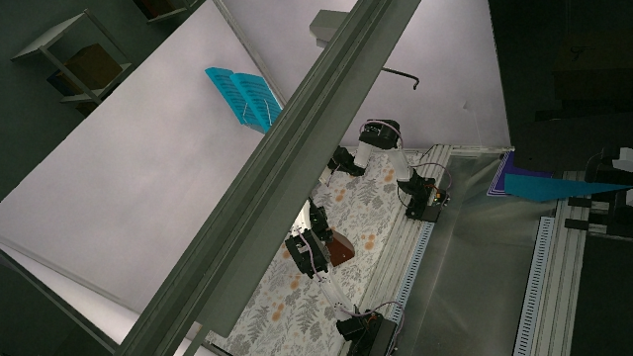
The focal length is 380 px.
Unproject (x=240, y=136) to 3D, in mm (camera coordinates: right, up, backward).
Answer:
(-361, 196, -1793)

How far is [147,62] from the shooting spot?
1415 millimetres

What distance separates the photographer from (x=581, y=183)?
1.302 meters

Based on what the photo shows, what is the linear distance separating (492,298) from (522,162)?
1.815ft

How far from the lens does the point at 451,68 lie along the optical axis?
139.5cm

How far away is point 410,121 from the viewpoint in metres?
1.704

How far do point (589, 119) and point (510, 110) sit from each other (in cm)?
144.5

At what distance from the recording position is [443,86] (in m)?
1.474

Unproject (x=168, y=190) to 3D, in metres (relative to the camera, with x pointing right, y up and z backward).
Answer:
(-0.598, -0.050, -1.521)

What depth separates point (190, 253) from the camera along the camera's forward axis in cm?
44.5

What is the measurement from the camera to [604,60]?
181.2cm

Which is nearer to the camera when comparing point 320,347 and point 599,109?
point 320,347

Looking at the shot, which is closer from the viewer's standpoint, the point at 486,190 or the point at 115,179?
the point at 115,179

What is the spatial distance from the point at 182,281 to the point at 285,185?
0.217m

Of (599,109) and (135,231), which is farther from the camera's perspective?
(599,109)

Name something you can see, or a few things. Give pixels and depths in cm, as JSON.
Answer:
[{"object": "teal pointed sheet", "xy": [561, 190], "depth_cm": 131.5}]

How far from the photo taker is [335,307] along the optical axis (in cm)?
118.3

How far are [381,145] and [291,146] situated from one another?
0.831 metres
